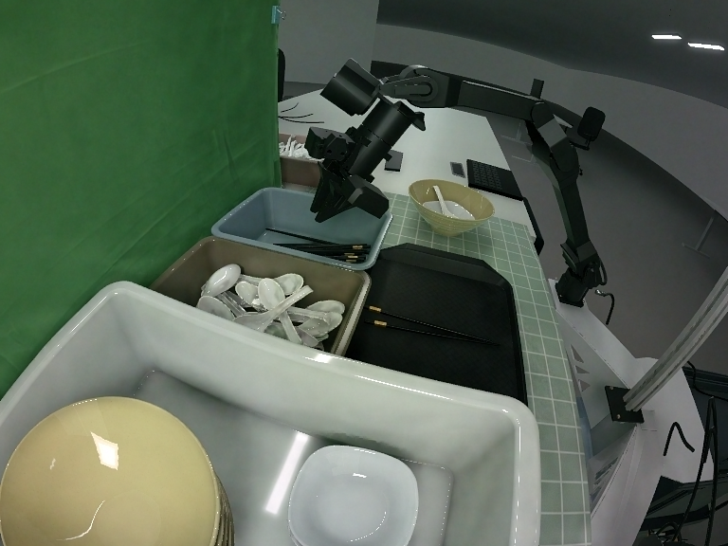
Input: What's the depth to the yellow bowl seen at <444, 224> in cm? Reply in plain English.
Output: The yellow bowl seen at <444, 224> sits about 74.5 centimetres away.
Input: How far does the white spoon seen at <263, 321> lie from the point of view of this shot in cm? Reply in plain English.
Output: That's 47.0 centimetres.
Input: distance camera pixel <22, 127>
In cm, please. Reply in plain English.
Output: Its depth is about 18.0 centimetres.
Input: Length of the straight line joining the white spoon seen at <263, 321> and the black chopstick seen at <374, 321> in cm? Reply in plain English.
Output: 17.9 centimetres
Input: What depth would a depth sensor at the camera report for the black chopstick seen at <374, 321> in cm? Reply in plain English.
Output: I'd say 54.4 centimetres.
